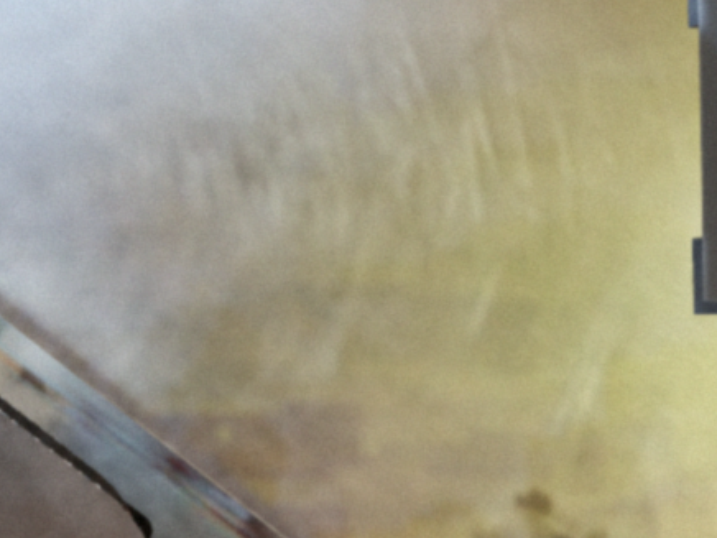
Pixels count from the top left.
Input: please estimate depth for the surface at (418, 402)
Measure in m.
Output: 0.190 meters.
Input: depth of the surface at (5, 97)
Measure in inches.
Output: 6.9 inches.
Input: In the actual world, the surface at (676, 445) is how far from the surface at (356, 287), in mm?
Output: 71 millimeters.
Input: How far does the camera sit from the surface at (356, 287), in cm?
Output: 18.9 centimeters.
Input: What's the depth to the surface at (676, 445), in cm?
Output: 20.4 centimeters.
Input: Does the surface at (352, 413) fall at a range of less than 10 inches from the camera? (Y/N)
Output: Y.
